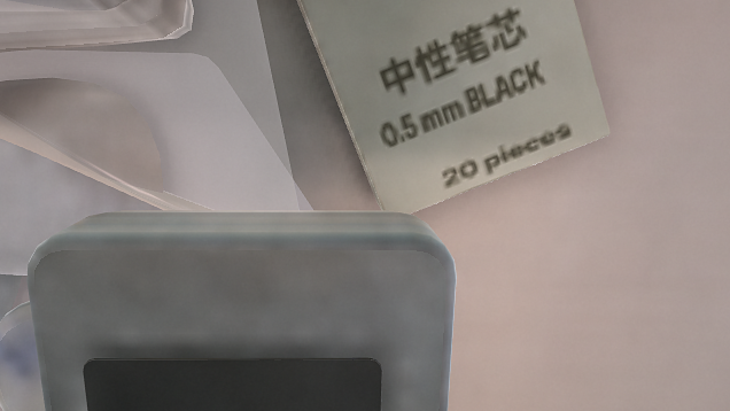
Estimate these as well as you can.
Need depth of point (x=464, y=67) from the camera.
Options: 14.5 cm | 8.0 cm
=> 14.5 cm
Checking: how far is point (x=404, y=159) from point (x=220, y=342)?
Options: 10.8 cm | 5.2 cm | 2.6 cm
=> 10.8 cm
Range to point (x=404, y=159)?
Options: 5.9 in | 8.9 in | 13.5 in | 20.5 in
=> 5.9 in
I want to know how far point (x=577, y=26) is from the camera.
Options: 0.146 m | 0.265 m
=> 0.146 m
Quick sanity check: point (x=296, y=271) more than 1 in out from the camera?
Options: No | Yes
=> Yes
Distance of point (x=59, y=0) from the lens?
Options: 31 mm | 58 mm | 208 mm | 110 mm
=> 110 mm
